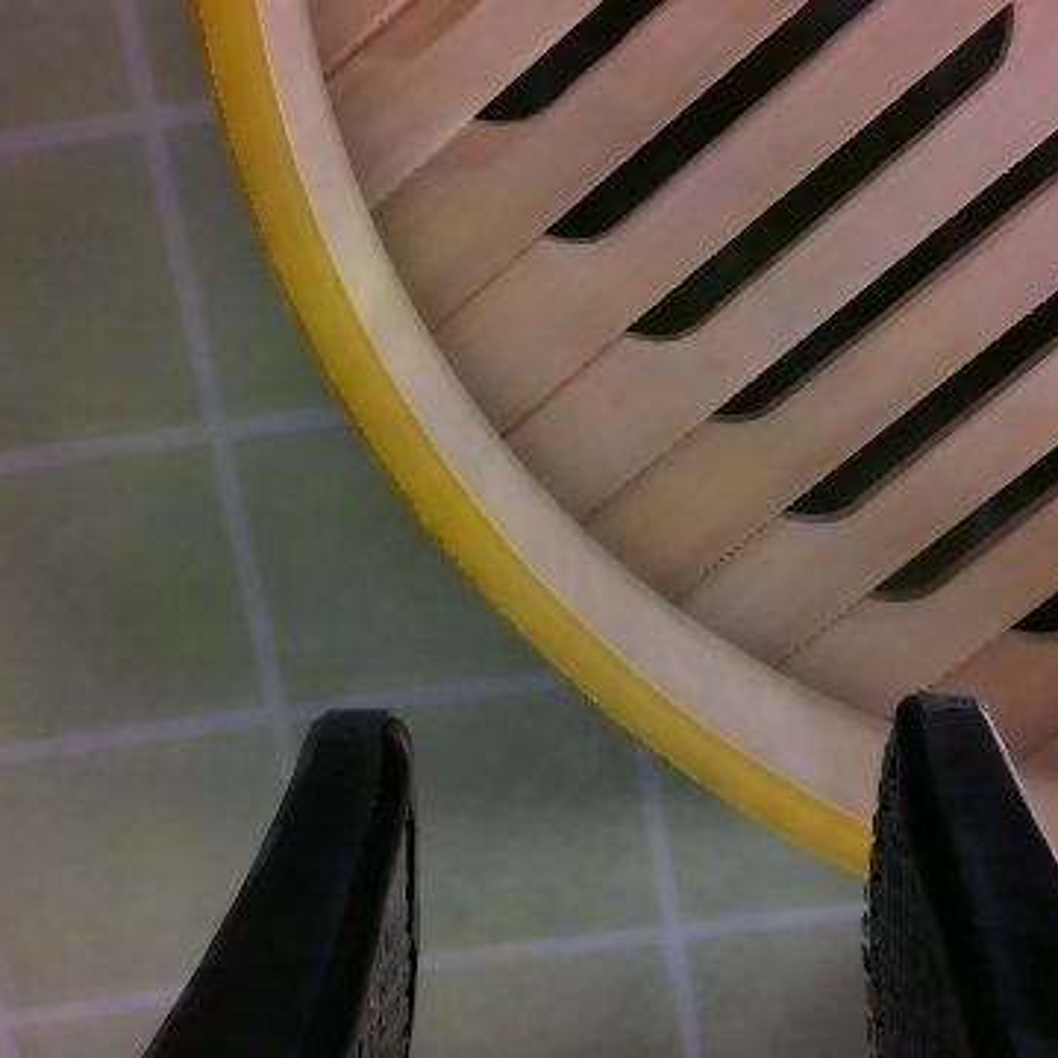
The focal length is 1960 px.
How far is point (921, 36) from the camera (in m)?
0.206
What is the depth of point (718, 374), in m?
0.217
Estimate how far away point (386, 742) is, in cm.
11.9
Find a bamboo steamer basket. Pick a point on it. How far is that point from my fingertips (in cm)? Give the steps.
Where the fingertips would meet: at (636, 798), depth ≈ 13.0 cm
Bamboo steamer basket: at (630, 504), depth ≈ 22.2 cm
Ahead = object depth − fingertip depth = 22.2 − 13.0 = 9.2 cm
Right of the fingertips ≈ 0.2 cm
Down from the fingertips ≈ -2.1 cm
Total distance = √(ahead² + right² + down²) = √(9.2² + 0.2² + (-2.1)²) = 9.4 cm
